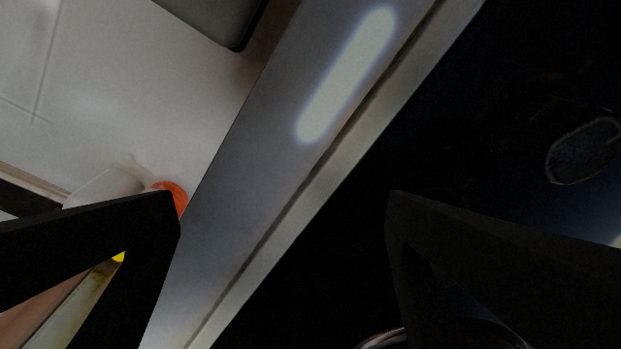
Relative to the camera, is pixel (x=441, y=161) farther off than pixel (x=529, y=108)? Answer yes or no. yes
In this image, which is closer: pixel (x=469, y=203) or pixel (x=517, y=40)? pixel (x=517, y=40)
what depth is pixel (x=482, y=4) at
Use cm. 15.2 cm
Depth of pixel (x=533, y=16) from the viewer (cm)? 15.6 cm
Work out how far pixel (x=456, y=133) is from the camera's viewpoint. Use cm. 18.4 cm
